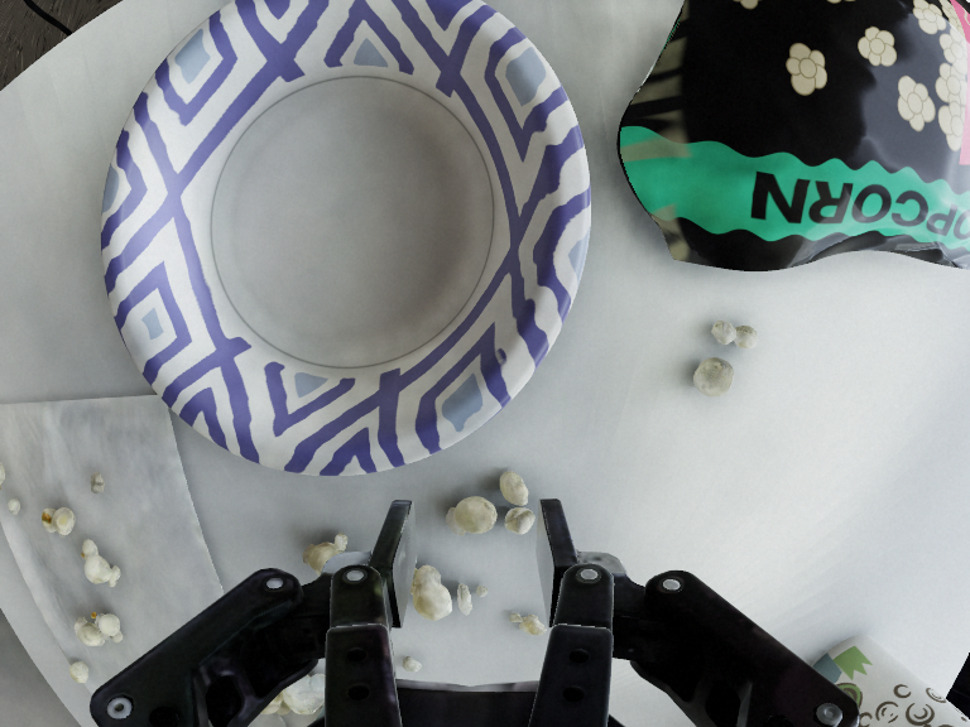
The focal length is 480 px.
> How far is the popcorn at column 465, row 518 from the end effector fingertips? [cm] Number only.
0.9
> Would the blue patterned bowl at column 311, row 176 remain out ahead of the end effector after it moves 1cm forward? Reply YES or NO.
YES.
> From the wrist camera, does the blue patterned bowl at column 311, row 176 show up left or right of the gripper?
left
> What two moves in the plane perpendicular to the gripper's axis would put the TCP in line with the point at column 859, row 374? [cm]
right: 15.6 / up: 4.4
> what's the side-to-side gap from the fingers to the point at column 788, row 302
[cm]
right: 11.4
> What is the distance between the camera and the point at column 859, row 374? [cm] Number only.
15.6
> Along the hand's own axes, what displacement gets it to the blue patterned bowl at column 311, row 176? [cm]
left: 5.5 / up: 11.2 / forward: 2.2
